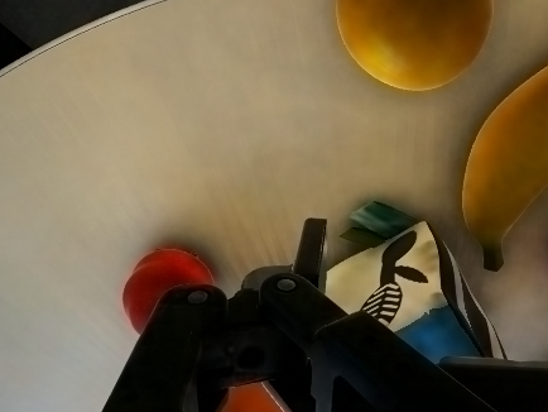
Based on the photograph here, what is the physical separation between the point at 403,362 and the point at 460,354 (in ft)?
0.420

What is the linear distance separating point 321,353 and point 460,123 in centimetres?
17.8

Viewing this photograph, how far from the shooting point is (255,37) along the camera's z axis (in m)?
0.241

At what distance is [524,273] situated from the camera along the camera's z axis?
10.66 inches

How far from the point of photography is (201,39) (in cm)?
24.5

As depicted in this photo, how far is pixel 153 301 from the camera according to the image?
26.3 centimetres

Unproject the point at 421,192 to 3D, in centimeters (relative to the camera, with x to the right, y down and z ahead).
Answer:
(7.6, -0.7, 26.0)

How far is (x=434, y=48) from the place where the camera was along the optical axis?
0.578 ft

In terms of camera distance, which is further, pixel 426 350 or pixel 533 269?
pixel 533 269

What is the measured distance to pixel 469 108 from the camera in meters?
0.238

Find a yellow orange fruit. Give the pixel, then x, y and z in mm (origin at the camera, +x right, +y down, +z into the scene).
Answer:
(428, 25), at (54, -62, 172)

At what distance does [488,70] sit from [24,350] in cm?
31.2

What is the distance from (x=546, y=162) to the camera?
0.206 m

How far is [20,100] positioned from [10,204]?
6.0cm

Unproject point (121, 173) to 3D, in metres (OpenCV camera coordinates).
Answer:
(-0.077, -0.017, 0.282)

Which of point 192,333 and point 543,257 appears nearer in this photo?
point 192,333

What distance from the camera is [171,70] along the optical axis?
25.4 cm

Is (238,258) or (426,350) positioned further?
(238,258)
